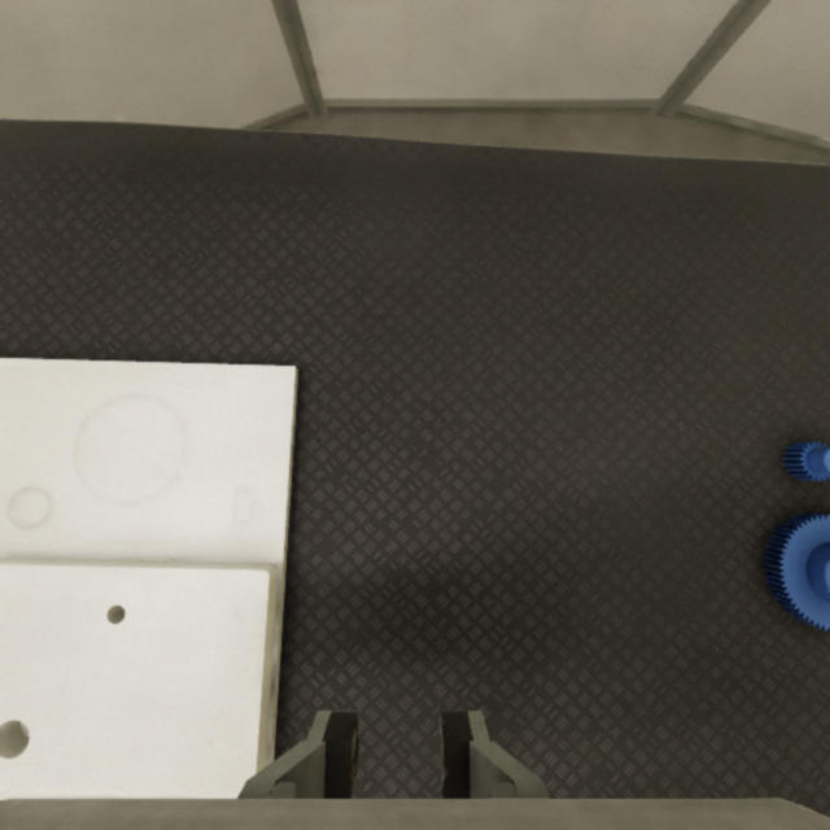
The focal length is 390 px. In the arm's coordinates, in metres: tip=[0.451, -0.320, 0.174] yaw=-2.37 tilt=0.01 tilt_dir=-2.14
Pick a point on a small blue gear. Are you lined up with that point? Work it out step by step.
Small blue gear: at (813, 462)
Where the gripper would land: (403, 631)
Offset right in the picture ≈ 0.227 m
Offset up in the picture ≈ 0.094 m
Picture right, in the arm's axes = (cos(yaw), sin(yaw)) = (cos(-2.37), sin(-2.37)) = (-0.717, -0.697)
Picture up, in the arm's axes = (-sin(yaw), cos(yaw)) = (0.697, -0.717)
Move = offset right × picture right + offset up × picture up = 0.227 × (-0.717, -0.697) + 0.094 × (0.697, -0.717) = (-0.097, -0.226) m
Goal = tip + move = (0.451, -0.320) + (-0.097, -0.226) = (0.354, -0.546) m
Length of the move = √((-0.097)² + (-0.226)²) = 0.246 m
Lined up (within 0.02 m)? 0.246 ≥ 0.02, so no
